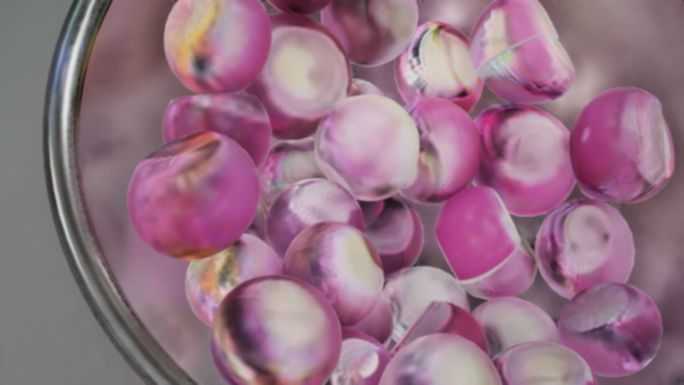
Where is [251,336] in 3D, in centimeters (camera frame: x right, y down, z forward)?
(-3.5, 5.5, 54.8)

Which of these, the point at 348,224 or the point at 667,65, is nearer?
the point at 348,224

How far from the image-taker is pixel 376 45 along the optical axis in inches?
26.89

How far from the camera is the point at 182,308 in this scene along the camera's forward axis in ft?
2.014

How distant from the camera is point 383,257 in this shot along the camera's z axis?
0.662 m

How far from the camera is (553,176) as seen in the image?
681 millimetres

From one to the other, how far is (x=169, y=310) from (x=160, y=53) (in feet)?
0.421

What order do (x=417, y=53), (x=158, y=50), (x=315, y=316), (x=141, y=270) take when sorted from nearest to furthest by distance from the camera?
(x=315, y=316) → (x=141, y=270) → (x=158, y=50) → (x=417, y=53)

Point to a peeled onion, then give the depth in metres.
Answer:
(169, 192), 0.576 metres

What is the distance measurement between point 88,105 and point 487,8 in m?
0.205

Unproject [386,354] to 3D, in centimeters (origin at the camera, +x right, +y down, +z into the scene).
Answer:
(1.9, 6.8, 59.9)

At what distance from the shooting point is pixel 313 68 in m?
0.660

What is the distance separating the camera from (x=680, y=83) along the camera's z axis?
70.0cm

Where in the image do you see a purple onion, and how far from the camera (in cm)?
(554, 74), 68.2 cm

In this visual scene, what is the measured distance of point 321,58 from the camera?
2.172 ft

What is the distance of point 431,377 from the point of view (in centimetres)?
55.9

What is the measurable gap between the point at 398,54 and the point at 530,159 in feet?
0.273

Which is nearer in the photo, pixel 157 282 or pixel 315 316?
pixel 315 316

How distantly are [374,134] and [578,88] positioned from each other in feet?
0.479
